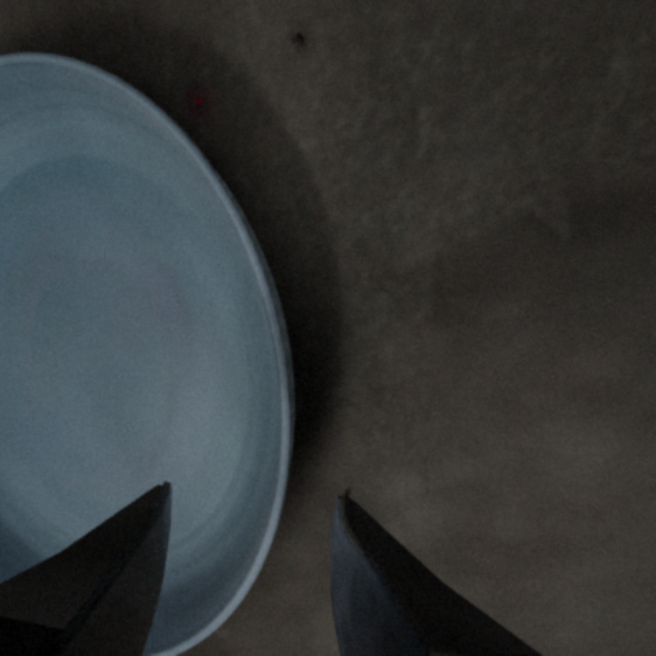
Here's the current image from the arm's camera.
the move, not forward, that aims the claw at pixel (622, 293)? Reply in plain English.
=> I'd say 82 mm to the right and 41 mm up.
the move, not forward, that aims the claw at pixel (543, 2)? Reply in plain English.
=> I'd say 64 mm to the right and 104 mm up.
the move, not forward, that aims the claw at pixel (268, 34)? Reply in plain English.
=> I'd say 3 mm to the right and 102 mm up.
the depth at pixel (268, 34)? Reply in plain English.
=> 177 mm, roughly.
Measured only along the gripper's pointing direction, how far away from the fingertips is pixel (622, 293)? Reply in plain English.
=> 22 mm more.
